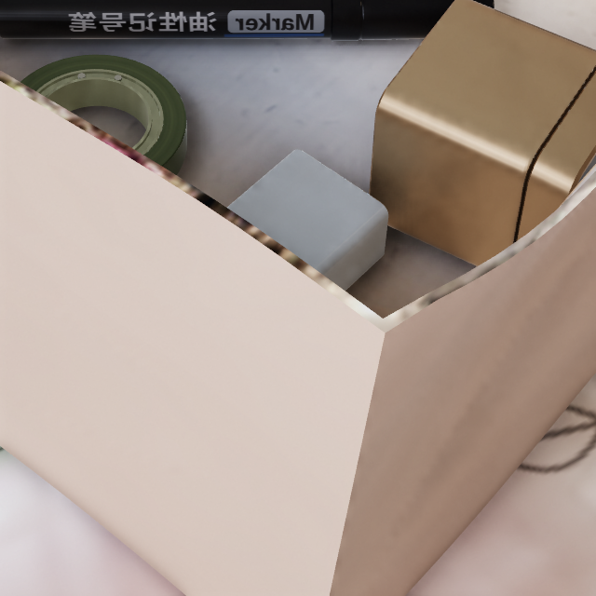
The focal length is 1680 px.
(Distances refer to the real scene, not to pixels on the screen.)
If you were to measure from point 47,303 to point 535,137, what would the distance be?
0.417 ft

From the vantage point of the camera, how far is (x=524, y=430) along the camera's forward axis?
37.8 cm

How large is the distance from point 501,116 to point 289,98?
8.4 cm

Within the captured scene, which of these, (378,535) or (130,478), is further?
(130,478)

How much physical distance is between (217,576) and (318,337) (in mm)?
99

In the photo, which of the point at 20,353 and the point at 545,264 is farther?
the point at 20,353

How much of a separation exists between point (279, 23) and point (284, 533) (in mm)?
184

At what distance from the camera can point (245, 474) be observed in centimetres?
31.3

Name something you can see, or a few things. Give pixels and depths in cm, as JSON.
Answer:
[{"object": "gold box", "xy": [440, 107], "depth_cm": 38.9}]

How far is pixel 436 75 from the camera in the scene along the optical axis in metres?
0.396

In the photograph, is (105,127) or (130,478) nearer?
(130,478)

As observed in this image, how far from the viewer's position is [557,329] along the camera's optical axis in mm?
360

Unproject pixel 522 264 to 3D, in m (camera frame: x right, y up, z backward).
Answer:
(0.037, 0.006, -0.277)

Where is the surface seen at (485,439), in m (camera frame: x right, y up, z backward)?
(0.040, -0.030, -0.356)

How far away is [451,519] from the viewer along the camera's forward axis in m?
0.365

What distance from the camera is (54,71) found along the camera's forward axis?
443 millimetres

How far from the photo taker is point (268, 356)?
28.2 cm

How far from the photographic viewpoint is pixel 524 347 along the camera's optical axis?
0.348 metres
